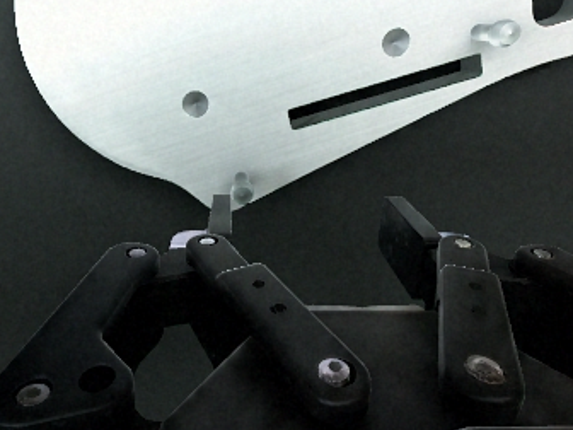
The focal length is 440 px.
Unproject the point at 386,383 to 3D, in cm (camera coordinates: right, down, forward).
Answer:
(1.7, 2.9, 8.1)

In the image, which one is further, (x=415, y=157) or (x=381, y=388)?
(x=415, y=157)

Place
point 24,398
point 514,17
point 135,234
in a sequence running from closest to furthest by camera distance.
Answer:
point 24,398 < point 514,17 < point 135,234

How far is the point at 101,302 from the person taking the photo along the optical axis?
0.297ft

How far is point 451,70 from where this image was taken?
0.242m

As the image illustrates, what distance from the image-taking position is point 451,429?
7.4cm

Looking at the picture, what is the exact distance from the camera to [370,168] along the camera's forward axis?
0.849 ft

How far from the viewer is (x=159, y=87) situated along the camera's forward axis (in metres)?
0.205

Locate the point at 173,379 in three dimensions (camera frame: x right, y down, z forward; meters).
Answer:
(-0.081, 0.115, 0.305)

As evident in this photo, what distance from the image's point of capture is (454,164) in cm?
26.5

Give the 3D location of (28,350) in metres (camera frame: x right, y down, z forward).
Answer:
(-0.047, 0.024, 0.076)

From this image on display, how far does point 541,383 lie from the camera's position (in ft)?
0.277

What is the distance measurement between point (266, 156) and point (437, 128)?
0.324 ft

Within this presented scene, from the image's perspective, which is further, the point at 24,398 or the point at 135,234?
the point at 135,234

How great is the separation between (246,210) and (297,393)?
0.625 ft

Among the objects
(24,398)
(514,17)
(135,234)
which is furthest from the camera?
(135,234)

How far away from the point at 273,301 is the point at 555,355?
82 millimetres

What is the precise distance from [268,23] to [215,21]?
2.4 centimetres

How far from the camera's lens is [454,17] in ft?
0.692

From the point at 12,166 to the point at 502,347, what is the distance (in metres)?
0.247

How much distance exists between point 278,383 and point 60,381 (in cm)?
3.7

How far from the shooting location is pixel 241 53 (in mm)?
204
